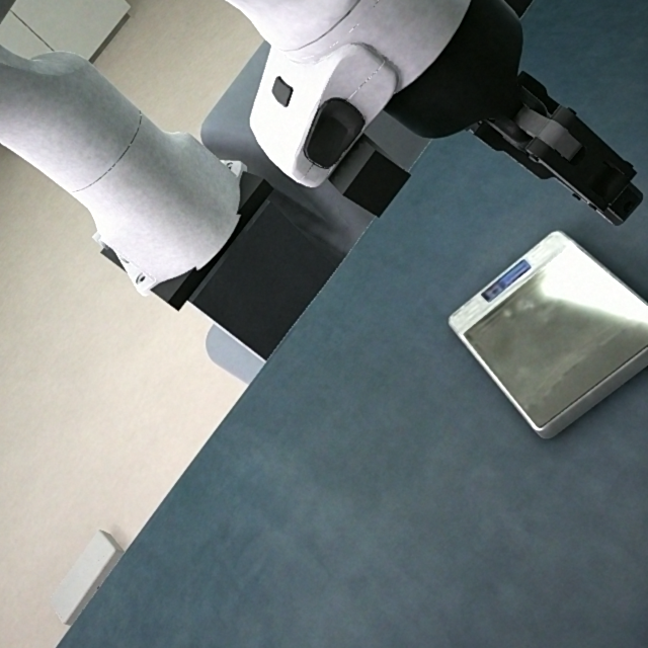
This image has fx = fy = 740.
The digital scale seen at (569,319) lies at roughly 48.4 cm from the camera.
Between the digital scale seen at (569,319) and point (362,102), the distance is 23.5 cm.
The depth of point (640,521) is 41.1 cm.
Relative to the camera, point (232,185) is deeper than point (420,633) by 35.6 cm.
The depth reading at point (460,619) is 44.1 cm.
